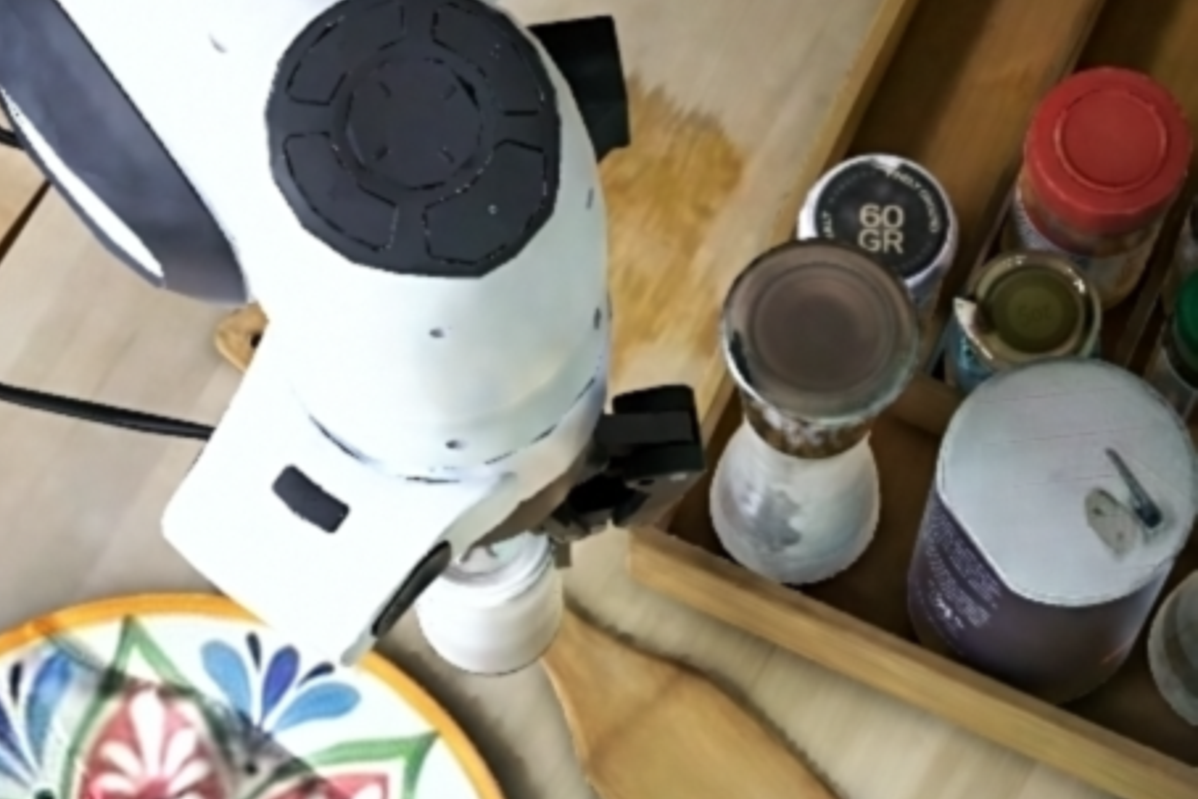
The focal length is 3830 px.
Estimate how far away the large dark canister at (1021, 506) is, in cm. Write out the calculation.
Real size ≈ 8.2 cm
Edge pixels: (937, 469), (1168, 572)
Apparent size = √((1168 − 937)² + (572 − 469)²) = 253 px
Distance from the camera = focal length × real size ÷ apparent size = 3830 × 8.2 ÷ 253 = 124.1 cm
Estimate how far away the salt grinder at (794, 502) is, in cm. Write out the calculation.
Real size ≈ 6.1 cm
Edge pixels: (710, 491), (878, 513)
Apparent size = √((878 − 710)² + (513 − 491)²) = 169 px
Distance from the camera = focal length × real size ÷ apparent size = 3830 × 6.1 ÷ 169 = 138.2 cm
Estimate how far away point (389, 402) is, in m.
0.934
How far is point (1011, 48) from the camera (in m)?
1.461
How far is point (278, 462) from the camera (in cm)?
100.2
